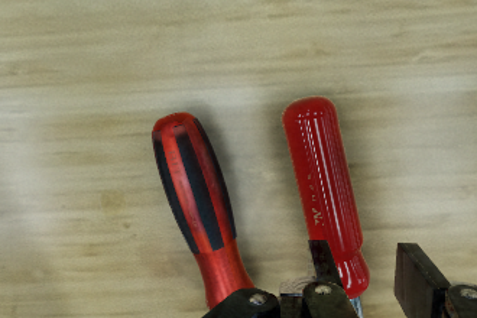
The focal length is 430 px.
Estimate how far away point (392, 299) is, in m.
0.25
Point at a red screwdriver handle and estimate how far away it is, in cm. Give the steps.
Position in the image: (175, 155)
Endpoints: (175, 217), (229, 199)
Apparent size = √((229 − 175)² + (217 − 199)²) = 57 px
True size ≈ 2.9 cm
Distance from the camera = focal length × true size / apparent size = 430 × 2.9 / 57 = 21.9 cm
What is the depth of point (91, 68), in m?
0.23
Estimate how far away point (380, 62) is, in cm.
22.3
